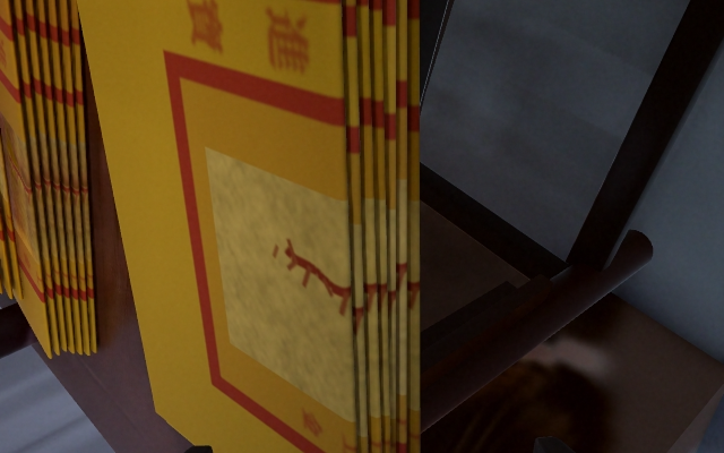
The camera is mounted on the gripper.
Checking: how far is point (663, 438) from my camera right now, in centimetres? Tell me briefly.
The distance from the camera to point (663, 438) is 57.3 centimetres.
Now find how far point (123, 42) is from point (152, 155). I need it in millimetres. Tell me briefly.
Taking depth into account, point (152, 155) and point (123, 42) are 35 millimetres apart.
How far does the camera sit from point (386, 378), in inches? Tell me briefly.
The camera sees point (386, 378) at a depth of 8.2 inches.
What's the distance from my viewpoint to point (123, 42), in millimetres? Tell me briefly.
The distance between the lens and point (123, 42) is 224 millimetres.
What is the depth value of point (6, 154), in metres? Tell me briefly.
Point (6, 154) sits 0.342 metres from the camera.
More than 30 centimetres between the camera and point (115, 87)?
nope
